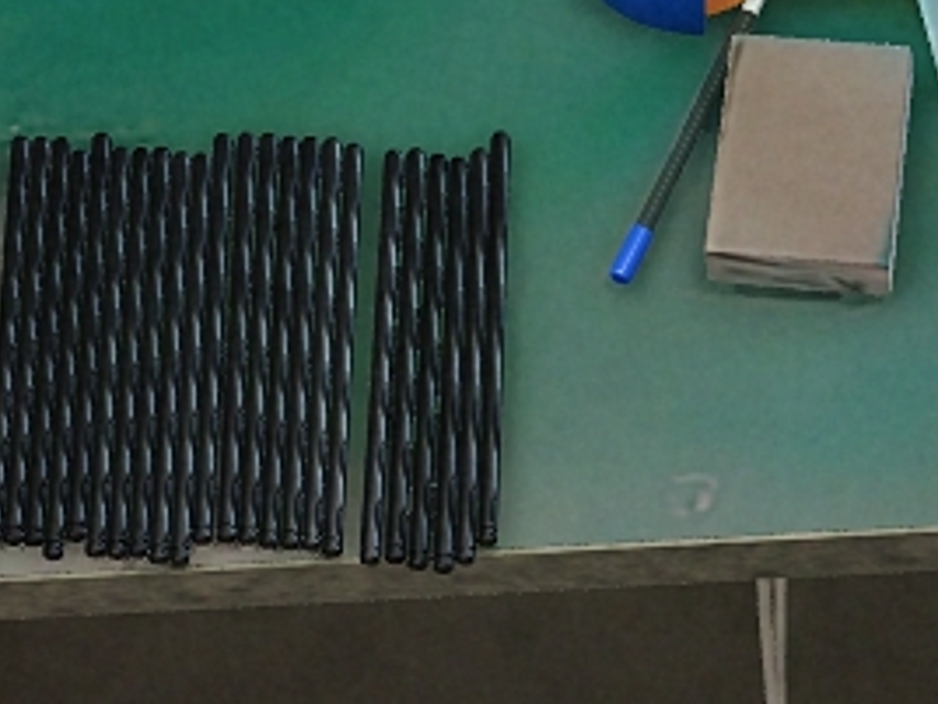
**what depth is the brown block at (813, 232) at
A rough figure will do.**
1.7 m

**Confirm or deny: the brown block at (813, 232) is wider than 0.2 m.**
no

